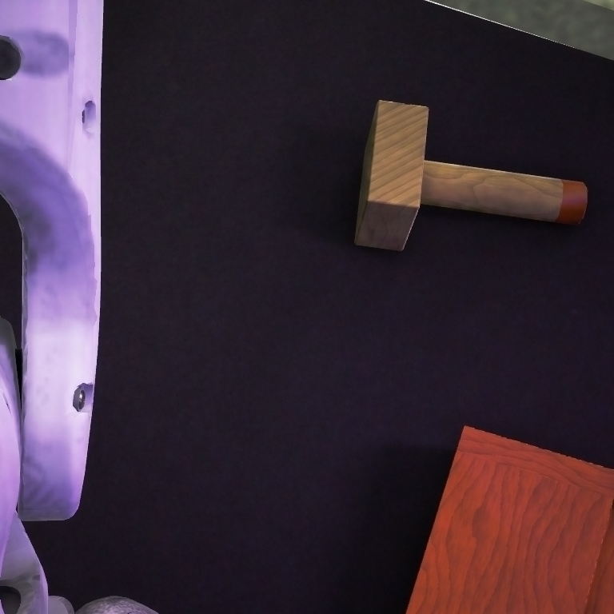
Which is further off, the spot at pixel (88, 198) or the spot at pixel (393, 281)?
the spot at pixel (393, 281)
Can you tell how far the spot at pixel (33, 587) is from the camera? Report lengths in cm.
29.3 centimeters
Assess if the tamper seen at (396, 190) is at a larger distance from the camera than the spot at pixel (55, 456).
yes
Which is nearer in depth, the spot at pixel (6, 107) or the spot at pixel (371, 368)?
the spot at pixel (6, 107)
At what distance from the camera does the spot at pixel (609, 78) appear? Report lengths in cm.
59.8 centimeters
